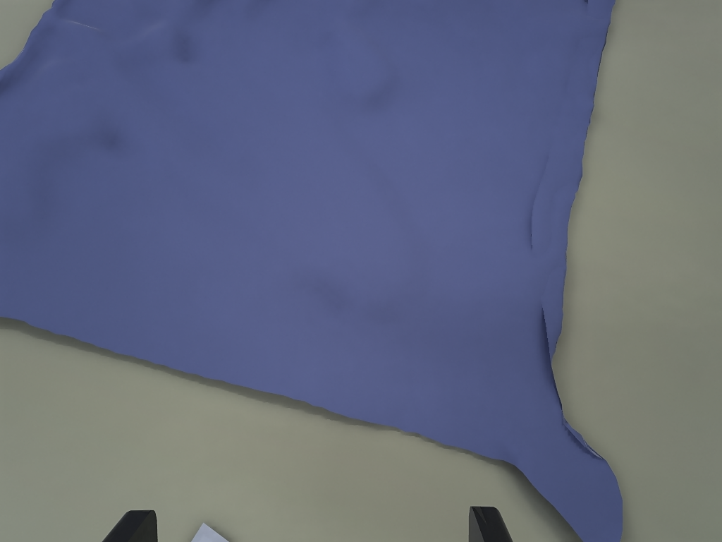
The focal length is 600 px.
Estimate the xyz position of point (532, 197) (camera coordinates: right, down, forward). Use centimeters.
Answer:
(11.0, -4.7, 38.7)

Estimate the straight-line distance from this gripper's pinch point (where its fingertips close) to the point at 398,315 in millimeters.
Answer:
186

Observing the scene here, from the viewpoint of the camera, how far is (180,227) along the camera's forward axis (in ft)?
1.226

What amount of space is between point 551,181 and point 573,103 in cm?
8.2

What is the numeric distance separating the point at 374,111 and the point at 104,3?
0.268m

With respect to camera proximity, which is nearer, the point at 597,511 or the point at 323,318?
the point at 597,511

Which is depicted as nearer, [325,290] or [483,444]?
[483,444]

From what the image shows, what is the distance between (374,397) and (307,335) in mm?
51

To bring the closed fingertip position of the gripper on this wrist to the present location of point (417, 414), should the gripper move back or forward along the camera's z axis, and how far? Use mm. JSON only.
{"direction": "forward", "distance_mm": 151}

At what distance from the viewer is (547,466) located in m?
0.286

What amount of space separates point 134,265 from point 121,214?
0.042m

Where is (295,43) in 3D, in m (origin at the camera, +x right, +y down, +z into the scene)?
(-0.052, -0.181, 0.479)

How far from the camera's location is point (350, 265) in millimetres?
350

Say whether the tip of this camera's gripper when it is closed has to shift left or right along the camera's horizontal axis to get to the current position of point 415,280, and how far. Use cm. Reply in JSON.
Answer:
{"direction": "right", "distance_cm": 4.3}

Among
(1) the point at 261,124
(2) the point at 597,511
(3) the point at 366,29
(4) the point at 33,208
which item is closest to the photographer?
(2) the point at 597,511

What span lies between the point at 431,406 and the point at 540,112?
0.781 ft

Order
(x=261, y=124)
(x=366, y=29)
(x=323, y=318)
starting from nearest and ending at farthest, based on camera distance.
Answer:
(x=323, y=318) < (x=261, y=124) < (x=366, y=29)

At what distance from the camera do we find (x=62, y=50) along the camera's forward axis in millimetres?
473

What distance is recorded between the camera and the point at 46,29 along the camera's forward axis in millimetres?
490

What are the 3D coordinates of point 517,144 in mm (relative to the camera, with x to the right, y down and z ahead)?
(108, -87, 413)

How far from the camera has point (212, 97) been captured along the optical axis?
0.434 m

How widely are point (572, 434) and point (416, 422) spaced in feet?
0.253

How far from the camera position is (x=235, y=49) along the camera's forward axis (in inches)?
18.64

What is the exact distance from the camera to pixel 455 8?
0.504m

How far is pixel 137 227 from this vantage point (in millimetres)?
374

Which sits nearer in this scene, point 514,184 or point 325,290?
point 325,290

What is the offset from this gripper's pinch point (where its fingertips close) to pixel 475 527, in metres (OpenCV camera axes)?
(0.038, -0.008, -0.019)
